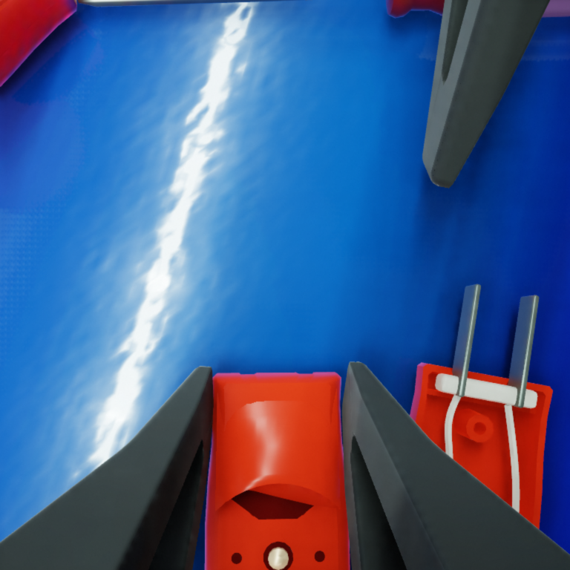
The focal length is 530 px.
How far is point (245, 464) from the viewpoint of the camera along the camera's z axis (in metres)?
0.107

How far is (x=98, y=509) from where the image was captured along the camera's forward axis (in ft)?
0.203

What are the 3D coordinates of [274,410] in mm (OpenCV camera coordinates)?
(-2, 26, 111)

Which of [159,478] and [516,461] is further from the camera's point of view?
[516,461]

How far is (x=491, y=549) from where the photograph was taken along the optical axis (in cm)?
5.4

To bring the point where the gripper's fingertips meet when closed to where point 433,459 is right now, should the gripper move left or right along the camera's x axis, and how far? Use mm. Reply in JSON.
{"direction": "right", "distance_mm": 21}

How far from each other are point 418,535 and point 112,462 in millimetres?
41

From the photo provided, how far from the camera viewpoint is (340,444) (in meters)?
0.113

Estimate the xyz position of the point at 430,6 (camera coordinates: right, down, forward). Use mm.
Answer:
(34, -65, 122)

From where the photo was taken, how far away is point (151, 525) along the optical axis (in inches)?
2.57

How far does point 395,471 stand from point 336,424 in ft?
0.142

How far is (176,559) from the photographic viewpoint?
0.299 ft

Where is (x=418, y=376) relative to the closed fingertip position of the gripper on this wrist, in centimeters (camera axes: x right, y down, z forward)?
(3.0, -0.1, 0.3)

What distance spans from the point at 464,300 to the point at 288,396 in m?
0.044

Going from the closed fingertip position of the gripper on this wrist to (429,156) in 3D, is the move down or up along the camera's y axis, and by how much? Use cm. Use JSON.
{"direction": "up", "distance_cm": 4.3}

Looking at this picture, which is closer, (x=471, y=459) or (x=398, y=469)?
(x=398, y=469)

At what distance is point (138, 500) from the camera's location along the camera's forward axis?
6.4cm

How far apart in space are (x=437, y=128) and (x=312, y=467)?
0.068m

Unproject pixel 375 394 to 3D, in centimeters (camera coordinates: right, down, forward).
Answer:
(1.6, 1.9, 9.1)

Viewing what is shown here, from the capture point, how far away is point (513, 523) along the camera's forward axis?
0.193 ft

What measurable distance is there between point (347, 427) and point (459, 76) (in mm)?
67

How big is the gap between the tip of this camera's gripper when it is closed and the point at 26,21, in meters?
0.095

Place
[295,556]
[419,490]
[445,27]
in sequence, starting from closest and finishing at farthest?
[419,490] < [445,27] < [295,556]

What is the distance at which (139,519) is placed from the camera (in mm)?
61

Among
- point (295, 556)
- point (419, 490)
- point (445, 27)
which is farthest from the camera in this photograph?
point (295, 556)

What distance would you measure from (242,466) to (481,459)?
55 millimetres
